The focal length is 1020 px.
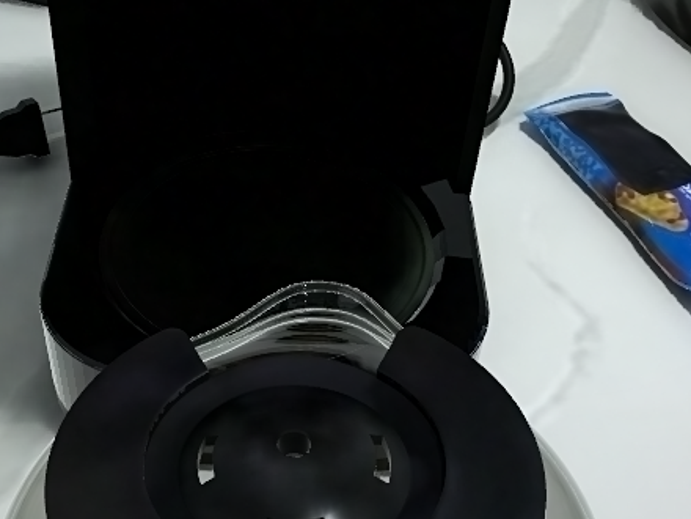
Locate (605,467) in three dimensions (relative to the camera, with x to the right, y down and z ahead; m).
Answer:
(0.084, 0.067, 0.338)

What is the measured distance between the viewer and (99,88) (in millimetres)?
345

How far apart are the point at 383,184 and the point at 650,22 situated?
257 millimetres

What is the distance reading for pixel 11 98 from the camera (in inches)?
18.29

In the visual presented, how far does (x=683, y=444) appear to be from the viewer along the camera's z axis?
348 millimetres

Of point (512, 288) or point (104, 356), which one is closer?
point (104, 356)

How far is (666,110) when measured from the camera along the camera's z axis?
1.619ft

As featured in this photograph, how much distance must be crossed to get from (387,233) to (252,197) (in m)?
0.05

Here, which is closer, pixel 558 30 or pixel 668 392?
pixel 668 392

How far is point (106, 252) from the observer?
33.1 cm

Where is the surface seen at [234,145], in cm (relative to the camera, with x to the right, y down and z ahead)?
(-4.1, -4.2, 37.8)

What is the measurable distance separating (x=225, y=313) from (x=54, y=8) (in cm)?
10.8

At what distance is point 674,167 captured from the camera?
0.44 m

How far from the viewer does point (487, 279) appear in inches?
15.72

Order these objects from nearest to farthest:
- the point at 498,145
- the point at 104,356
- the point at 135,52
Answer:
the point at 104,356, the point at 135,52, the point at 498,145

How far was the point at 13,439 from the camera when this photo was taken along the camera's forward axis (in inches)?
12.85

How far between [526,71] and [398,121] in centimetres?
16.1
